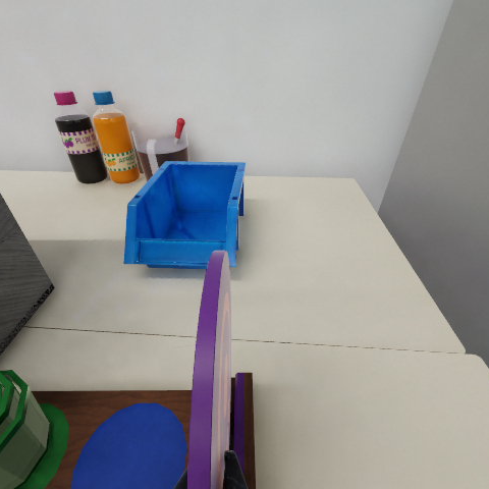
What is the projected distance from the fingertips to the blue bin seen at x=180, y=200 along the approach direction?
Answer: 14.5 inches
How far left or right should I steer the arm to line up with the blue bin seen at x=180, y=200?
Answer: left 3.5 inches
